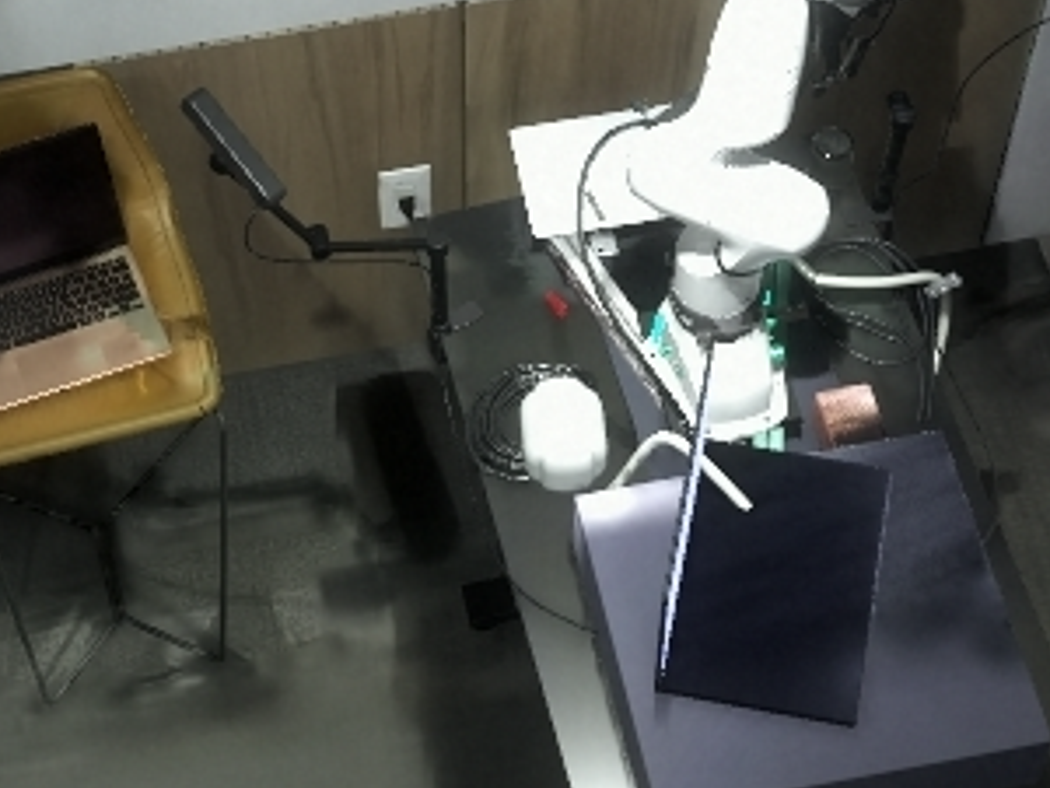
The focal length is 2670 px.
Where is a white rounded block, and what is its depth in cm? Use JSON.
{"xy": [568, 450], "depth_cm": 339.9}
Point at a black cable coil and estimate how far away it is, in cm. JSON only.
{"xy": [516, 376], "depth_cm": 358.8}
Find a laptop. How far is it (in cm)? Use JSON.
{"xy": [36, 327], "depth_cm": 383.7}
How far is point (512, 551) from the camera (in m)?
3.445
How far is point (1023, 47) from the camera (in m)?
4.283
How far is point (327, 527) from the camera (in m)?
4.495
